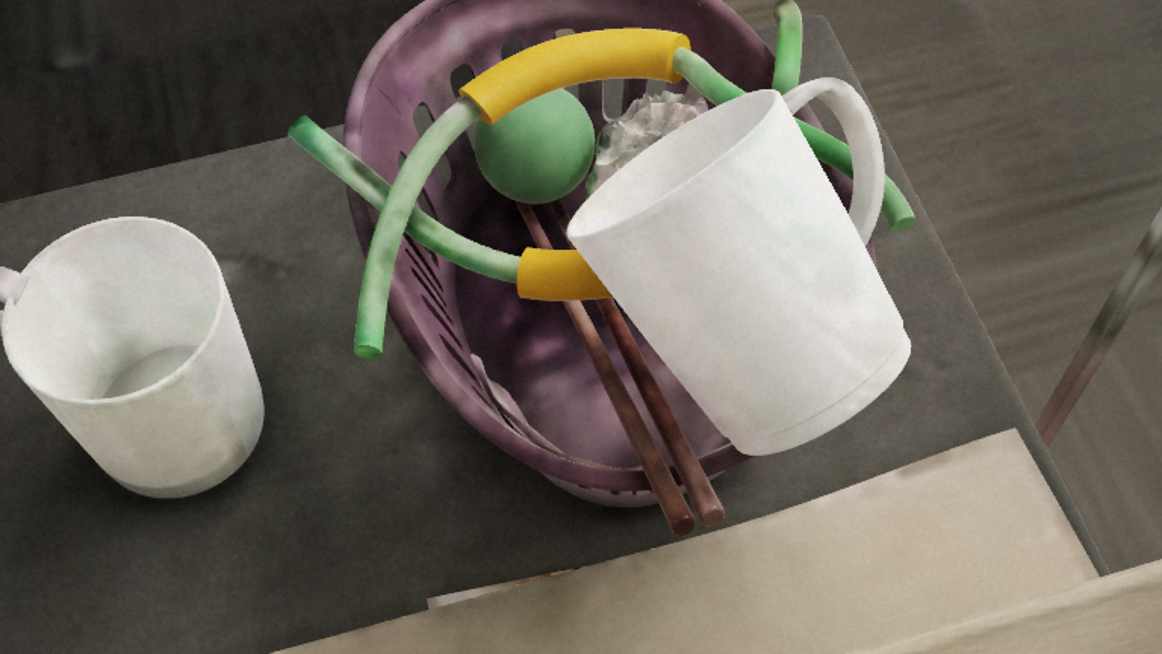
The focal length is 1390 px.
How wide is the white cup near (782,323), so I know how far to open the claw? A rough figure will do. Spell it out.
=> Nine centimetres
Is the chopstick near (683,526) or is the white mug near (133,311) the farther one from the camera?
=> The white mug
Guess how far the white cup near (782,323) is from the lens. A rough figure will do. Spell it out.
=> Thirty-eight centimetres
